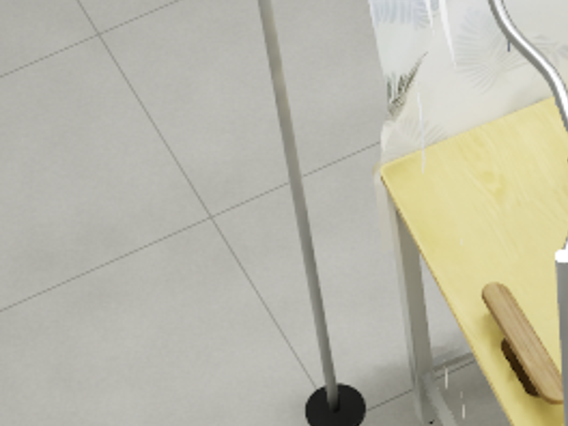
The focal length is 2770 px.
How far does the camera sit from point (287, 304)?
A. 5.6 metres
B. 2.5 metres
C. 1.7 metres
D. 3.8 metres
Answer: A
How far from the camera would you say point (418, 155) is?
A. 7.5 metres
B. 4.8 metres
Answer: B
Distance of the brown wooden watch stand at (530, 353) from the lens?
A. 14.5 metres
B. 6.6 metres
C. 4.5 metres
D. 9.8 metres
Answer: C
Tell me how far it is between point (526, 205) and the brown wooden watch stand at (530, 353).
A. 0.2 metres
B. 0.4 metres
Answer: B
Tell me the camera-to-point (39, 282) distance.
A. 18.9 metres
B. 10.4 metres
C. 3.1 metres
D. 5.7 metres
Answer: D
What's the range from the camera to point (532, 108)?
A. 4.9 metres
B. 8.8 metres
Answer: A
